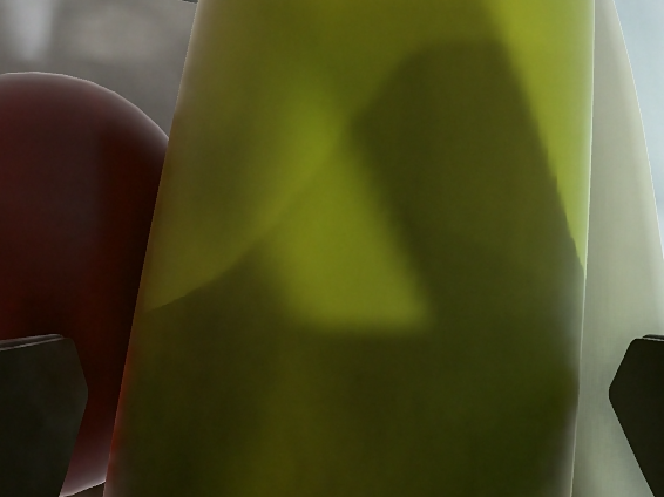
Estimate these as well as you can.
How long is a straight line from the fingertips to the spot at pixel column 87, row 86, in cm? Leave out the unit.
Answer: 8.1
Camera view: the spot at pixel column 81, row 484 left or right of the gripper?
Answer: left
What is the depth gap between the gripper fingertips and the spot at pixel column 81, row 484, along the approach direction only, in cm? Leave out the unit.
Answer: 1.0
